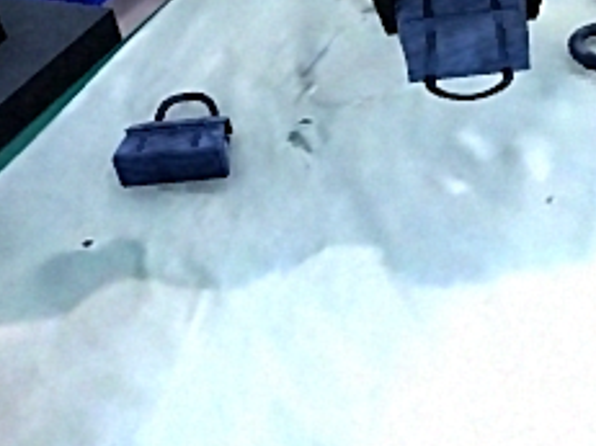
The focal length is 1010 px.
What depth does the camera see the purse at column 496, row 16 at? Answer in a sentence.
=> From the viewpoint of this photo, the purse at column 496, row 16 is 32.5 cm away.
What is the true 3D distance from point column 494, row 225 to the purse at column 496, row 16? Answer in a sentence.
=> Measured point to point, point column 494, row 225 and the purse at column 496, row 16 are 9.1 cm apart.
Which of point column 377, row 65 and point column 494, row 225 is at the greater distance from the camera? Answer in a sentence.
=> For point column 377, row 65 versus point column 494, row 225, the deeper object is point column 377, row 65.
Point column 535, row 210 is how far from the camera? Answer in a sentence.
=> Point column 535, row 210 has a depth from the camera of 38.4 cm.
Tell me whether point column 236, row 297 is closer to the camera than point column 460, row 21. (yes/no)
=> No.
